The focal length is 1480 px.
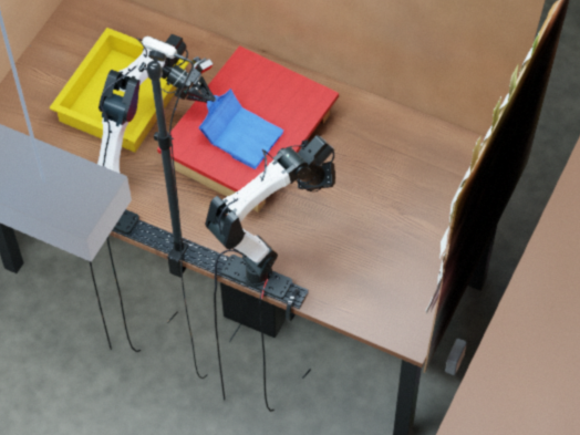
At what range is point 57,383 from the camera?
16.250ft

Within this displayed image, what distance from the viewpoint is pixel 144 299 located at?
512.2 cm

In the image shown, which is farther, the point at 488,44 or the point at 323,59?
the point at 323,59

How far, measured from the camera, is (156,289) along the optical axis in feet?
16.871

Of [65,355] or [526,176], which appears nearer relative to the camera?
[65,355]

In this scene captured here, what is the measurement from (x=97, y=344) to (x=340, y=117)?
1169mm

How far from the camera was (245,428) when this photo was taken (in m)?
4.858

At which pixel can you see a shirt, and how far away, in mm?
(240, 140), 4424 mm

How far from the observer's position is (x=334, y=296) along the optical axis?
4279 mm

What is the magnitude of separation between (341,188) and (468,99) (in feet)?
1.544

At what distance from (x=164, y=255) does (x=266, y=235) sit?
305mm

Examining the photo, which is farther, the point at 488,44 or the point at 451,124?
the point at 451,124

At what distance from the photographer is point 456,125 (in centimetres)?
459.9

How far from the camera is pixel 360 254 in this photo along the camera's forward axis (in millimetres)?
4354

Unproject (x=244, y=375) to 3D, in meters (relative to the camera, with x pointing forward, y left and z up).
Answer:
(4.961, 0.153, -0.528)

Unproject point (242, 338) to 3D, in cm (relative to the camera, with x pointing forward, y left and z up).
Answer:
(503.7, 15.9, -40.9)

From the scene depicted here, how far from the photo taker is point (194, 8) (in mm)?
4756

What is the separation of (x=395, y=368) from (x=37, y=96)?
1.479 meters
